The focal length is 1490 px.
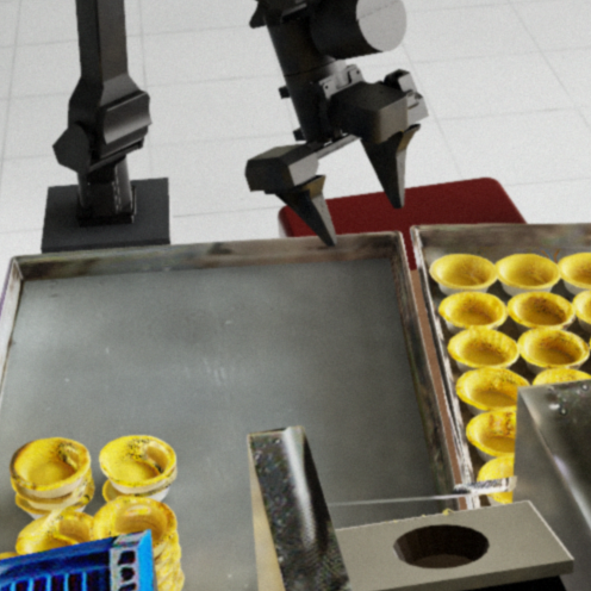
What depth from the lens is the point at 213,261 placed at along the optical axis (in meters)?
1.525

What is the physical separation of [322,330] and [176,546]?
0.382 meters

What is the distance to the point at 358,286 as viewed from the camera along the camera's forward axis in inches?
58.39

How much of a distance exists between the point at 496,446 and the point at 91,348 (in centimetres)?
40.4

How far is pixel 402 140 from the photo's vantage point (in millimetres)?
1364

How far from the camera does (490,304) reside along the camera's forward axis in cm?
141.0

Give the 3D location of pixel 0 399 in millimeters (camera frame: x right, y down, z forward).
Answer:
(-267, 94, 1348)

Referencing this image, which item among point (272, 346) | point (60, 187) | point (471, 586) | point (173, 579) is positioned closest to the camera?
point (471, 586)

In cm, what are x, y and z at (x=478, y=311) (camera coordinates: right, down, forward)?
(17.3, 1.5, 141.6)

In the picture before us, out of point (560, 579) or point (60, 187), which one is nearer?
point (560, 579)

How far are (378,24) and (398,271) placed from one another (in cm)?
32.0

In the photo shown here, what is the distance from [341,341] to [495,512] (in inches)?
21.50

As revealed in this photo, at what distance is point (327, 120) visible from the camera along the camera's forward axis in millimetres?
1303

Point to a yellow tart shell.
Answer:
(458, 318)

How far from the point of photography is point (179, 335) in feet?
4.671

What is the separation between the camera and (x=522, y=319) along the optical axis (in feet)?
4.523

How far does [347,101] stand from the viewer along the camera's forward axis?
1.286 metres

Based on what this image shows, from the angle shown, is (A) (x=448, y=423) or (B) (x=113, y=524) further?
(A) (x=448, y=423)
